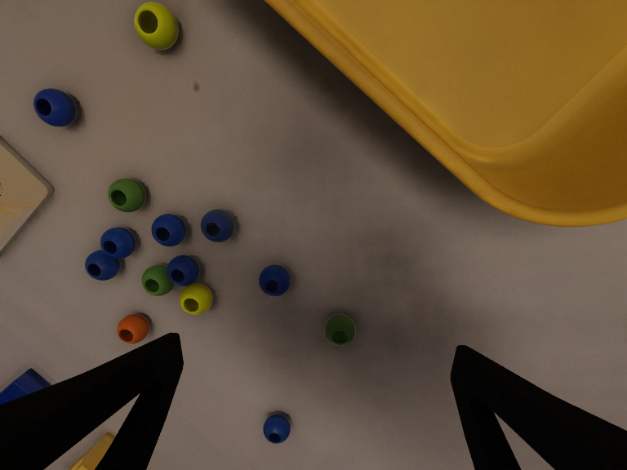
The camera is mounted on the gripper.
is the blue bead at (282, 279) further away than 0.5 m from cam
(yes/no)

no

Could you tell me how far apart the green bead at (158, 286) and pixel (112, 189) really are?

0.063 m

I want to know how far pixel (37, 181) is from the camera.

0.193 m

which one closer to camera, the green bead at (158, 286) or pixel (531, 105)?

pixel (531, 105)

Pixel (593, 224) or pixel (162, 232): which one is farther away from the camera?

pixel (162, 232)

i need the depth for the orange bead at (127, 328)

0.208 m

